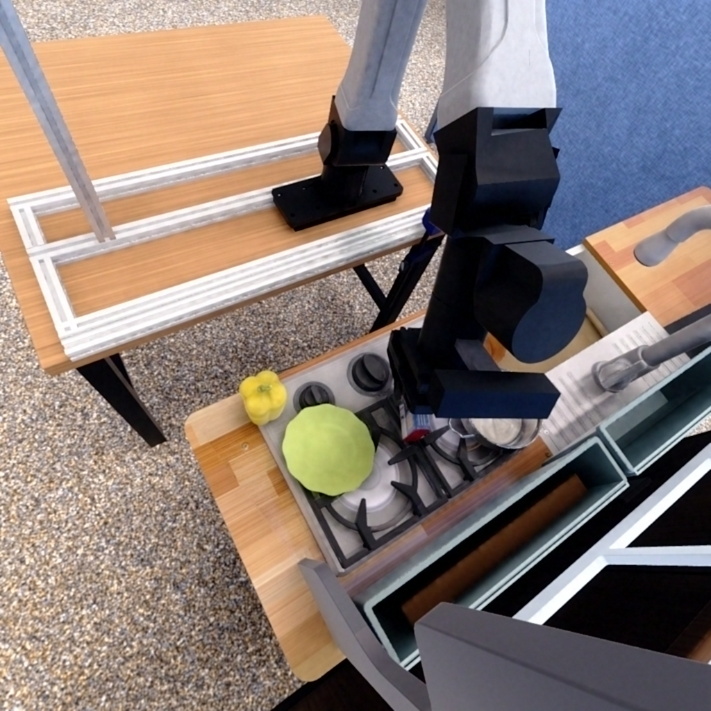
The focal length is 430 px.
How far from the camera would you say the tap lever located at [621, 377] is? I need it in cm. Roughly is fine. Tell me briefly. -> Around 54 cm.
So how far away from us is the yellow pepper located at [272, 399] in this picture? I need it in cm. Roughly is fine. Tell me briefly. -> The depth is 43 cm.
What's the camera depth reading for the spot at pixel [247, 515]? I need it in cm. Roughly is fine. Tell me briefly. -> Close to 45 cm.
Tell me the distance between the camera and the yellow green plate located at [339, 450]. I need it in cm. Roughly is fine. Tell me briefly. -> Roughly 46 cm from the viewpoint.
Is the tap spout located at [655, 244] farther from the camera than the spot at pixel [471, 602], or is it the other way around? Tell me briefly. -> That's the tap spout located at [655, 244].
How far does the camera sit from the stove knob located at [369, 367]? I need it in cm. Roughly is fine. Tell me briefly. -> 51 cm from the camera.
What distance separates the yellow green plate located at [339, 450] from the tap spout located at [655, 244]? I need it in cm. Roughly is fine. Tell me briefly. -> Estimated: 45 cm.
